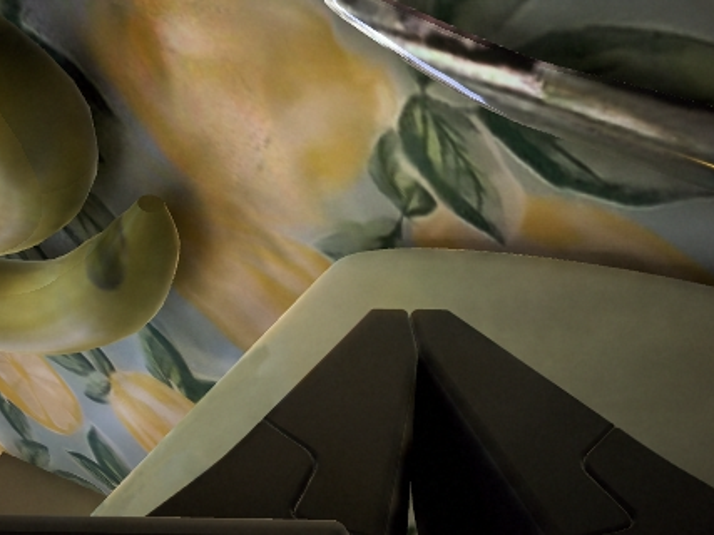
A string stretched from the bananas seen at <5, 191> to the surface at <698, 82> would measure 178 millimetres.
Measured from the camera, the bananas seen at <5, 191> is 263 millimetres away.
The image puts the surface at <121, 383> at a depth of 386 millimetres.
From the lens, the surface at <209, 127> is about 249 millimetres away.
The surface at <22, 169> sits 253 millimetres from the camera.
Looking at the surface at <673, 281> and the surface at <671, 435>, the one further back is the surface at <673, 281>.
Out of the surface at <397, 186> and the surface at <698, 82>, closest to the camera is the surface at <698, 82>.
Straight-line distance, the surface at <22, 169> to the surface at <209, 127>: 50 millimetres.
